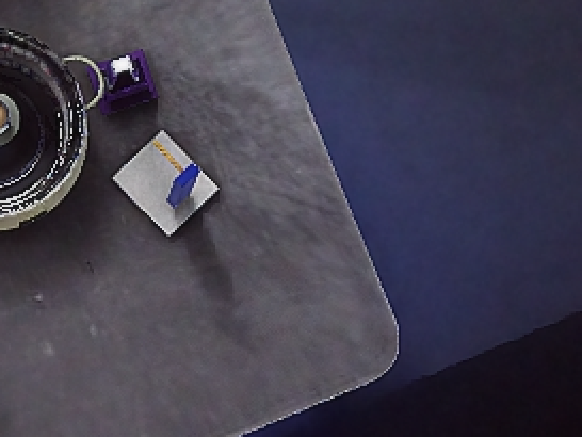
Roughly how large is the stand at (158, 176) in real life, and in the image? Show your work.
Real size ≈ 10.6 cm
Edge pixels: (136, 153), (193, 213)
Size in the image = √((193 − 136)² + (213 − 153)²) = 83 px
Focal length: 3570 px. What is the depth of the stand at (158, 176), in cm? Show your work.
Distance = focal length × real size / size in the image = 3570 × 10.6 / 83 = 455.9 cm
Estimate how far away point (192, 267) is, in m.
4.60
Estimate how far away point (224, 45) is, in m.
4.63
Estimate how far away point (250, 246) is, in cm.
460.7
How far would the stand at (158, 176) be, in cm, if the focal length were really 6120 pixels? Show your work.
Distance = focal length × real size / size in the image = 6120 × 10.6 / 83 = 781.6 cm
